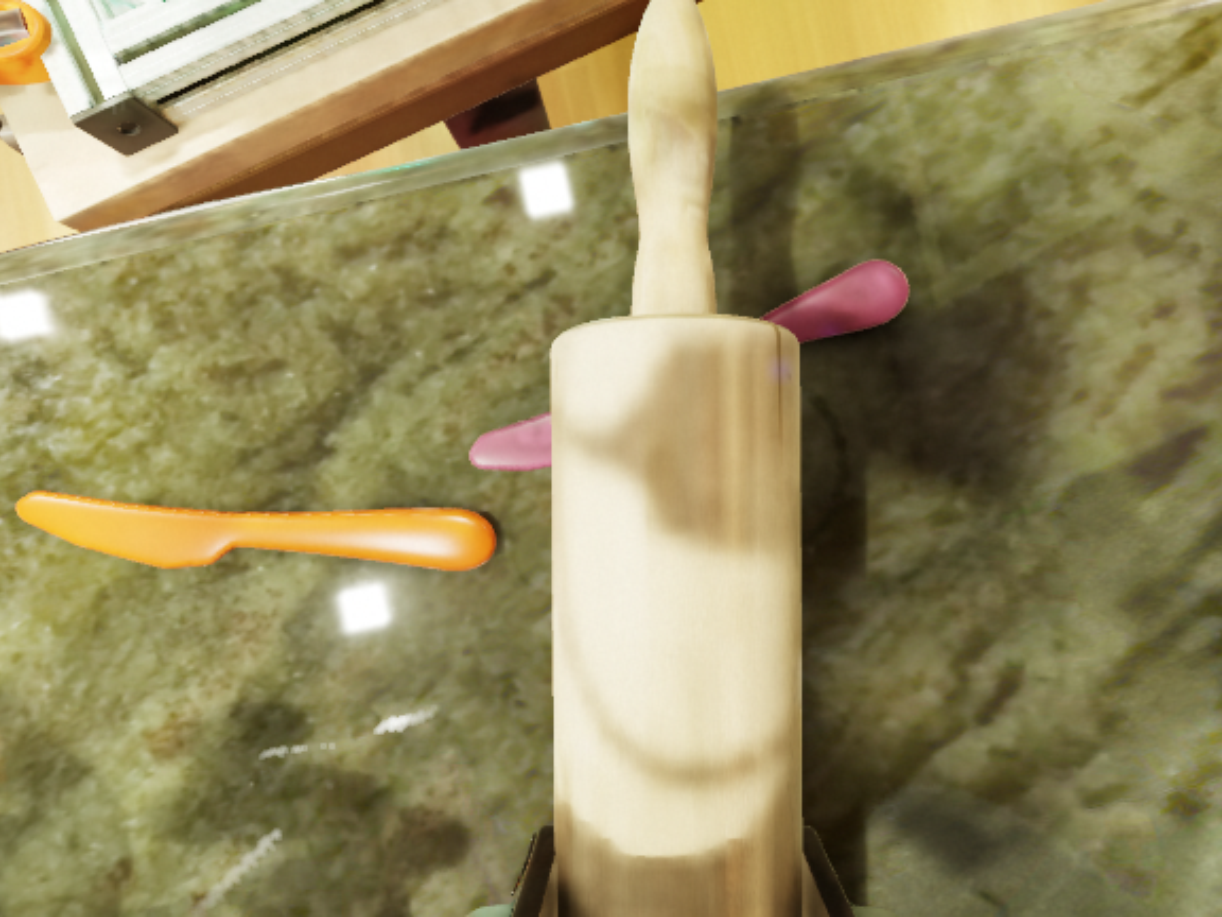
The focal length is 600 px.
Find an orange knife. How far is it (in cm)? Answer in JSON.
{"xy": [102, 521], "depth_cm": 21.6}
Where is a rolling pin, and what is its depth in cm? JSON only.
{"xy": [709, 699], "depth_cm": 12.6}
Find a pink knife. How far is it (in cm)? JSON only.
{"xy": [832, 310], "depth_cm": 21.4}
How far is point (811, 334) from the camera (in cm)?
21.6
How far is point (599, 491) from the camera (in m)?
0.13
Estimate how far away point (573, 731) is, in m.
0.14
